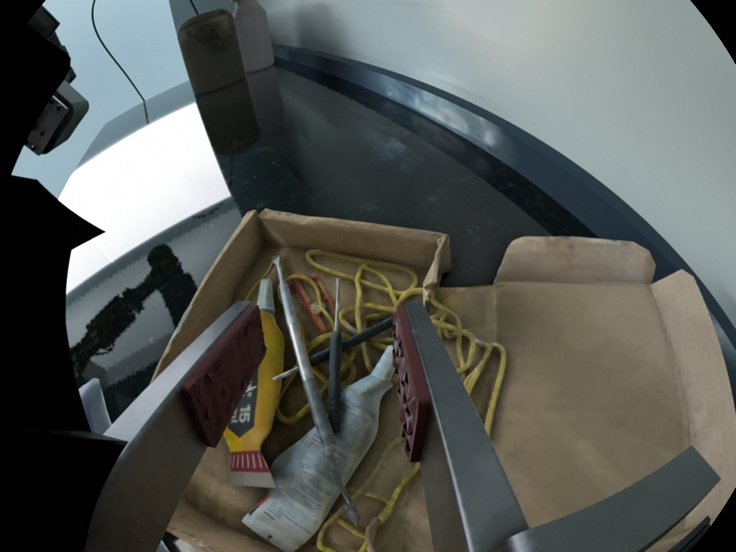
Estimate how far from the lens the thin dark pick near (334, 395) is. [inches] About 4.4 inches.
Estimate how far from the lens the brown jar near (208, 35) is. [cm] Its depth is about 38.4 centimetres.
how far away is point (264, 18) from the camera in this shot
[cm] It's 46.4 centimetres away.
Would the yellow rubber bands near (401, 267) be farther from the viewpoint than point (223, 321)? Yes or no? Yes
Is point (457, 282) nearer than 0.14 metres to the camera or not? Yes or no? No
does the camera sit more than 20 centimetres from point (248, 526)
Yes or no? No
